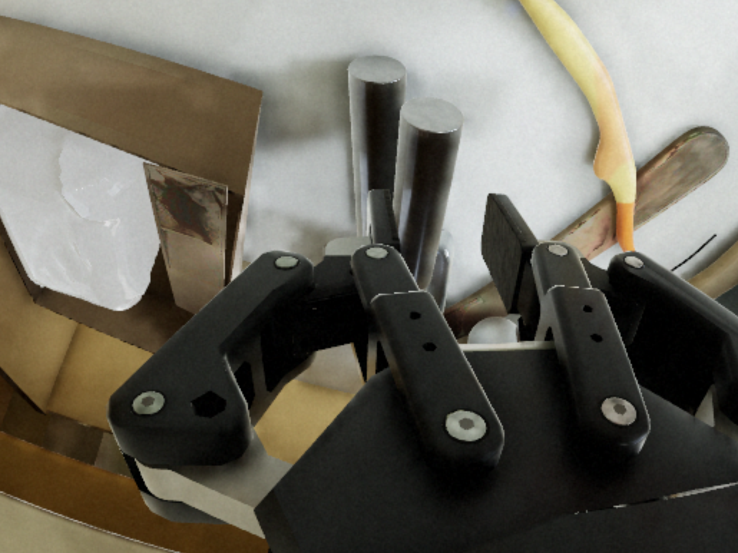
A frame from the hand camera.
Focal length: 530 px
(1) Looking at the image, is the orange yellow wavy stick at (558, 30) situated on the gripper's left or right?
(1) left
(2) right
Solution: 2
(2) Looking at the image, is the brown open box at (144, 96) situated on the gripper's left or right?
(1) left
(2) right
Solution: 1
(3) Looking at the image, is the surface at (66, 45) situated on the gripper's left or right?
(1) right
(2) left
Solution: 2
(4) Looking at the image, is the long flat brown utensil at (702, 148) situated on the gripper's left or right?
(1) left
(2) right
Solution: 2
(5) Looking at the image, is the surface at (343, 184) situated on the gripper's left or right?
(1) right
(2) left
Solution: 2
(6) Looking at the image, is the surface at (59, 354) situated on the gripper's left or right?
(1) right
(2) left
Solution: 2
